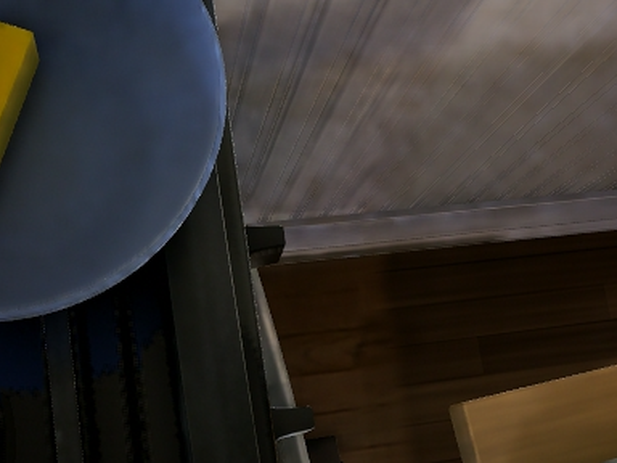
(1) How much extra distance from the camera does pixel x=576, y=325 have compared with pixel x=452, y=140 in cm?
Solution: ~42.9cm.
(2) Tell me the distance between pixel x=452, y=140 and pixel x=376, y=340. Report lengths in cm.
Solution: ~45.3cm.
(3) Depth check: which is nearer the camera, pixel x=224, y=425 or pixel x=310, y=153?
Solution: Pixel x=224, y=425.
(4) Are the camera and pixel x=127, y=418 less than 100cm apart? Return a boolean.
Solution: True
